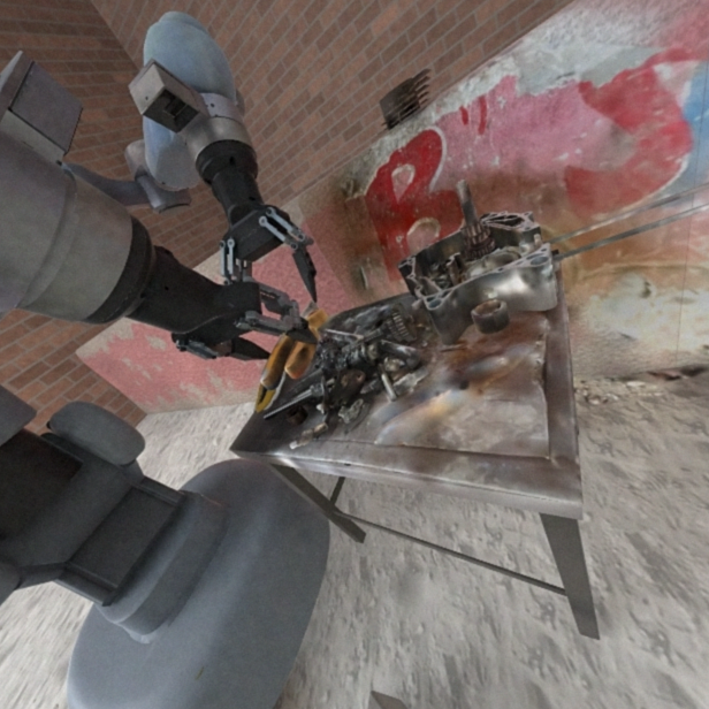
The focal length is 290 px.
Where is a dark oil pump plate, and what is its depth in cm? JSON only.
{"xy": [349, 391], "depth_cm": 39.0}
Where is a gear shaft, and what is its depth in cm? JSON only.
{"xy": [478, 244], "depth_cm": 44.3}
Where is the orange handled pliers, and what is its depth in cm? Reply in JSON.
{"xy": [297, 352], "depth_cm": 30.5}
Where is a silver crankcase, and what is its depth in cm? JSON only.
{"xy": [516, 283], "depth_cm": 35.1}
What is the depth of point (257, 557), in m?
0.562
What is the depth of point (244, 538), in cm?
60.1
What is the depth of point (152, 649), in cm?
51.3
